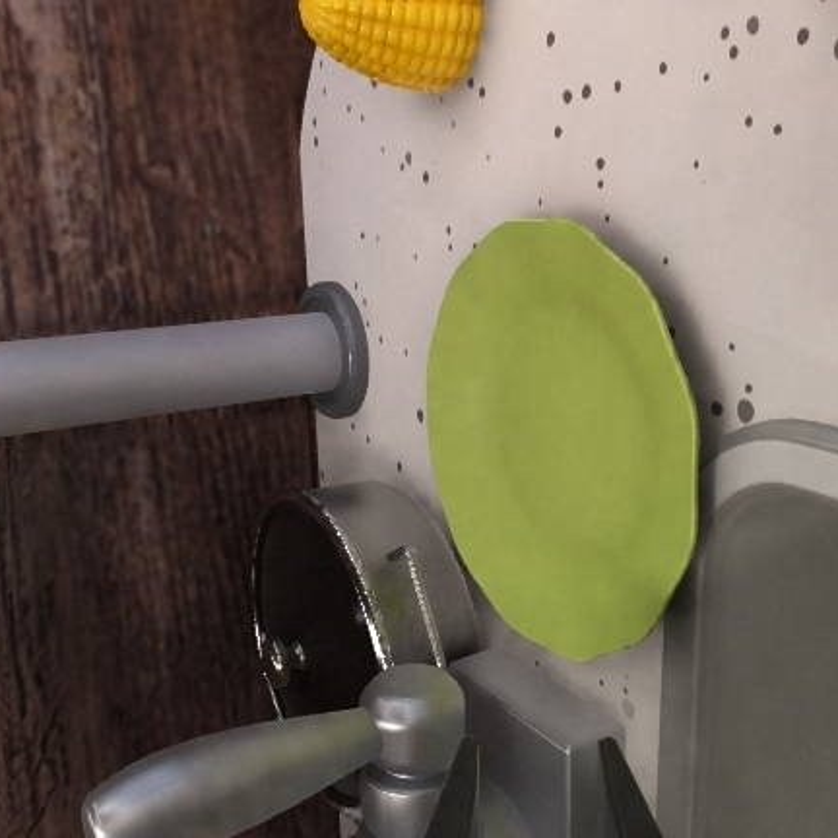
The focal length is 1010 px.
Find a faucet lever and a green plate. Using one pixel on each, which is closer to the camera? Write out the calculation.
Faucet lever: pixel (249, 767), depth ≈ 20.2 cm
Green plate: pixel (590, 451), depth ≈ 22.3 cm
Compare the depths: 20.2 < 22.3
Closer to the camera: faucet lever
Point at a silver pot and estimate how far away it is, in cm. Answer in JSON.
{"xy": [414, 567], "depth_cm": 26.0}
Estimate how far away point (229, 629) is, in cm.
35.4
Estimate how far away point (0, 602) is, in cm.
30.9
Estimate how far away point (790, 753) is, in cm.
22.3
